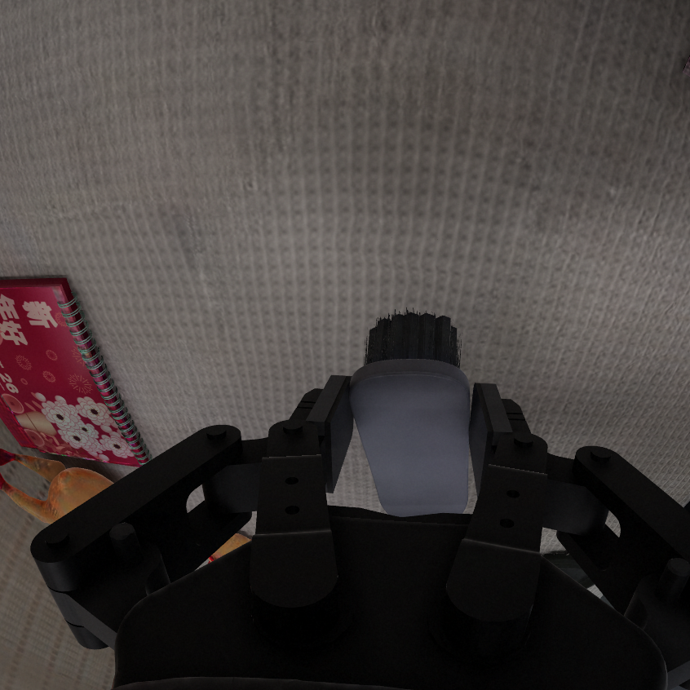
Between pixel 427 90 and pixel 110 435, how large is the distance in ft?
1.23

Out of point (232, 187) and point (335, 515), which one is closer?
point (335, 515)

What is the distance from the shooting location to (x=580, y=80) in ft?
0.57

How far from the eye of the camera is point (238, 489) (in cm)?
11.1

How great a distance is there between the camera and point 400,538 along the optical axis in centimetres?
7.7

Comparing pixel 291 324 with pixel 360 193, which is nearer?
pixel 360 193

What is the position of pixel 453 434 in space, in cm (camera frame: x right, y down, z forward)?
(3.6, 3.0, 15.6)

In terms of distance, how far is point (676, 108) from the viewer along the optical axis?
0.17m

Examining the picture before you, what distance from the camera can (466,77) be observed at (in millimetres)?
185

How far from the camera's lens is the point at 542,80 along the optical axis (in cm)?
17.7

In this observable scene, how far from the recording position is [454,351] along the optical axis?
0.508 ft

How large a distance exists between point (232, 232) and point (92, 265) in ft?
0.35

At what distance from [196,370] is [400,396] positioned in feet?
0.75

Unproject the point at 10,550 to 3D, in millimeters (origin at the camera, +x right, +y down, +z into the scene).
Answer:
(-467, 261, 503)

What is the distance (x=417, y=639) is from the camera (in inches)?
2.21

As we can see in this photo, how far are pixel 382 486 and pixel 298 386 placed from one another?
153mm

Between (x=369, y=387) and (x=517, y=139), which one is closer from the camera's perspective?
(x=369, y=387)
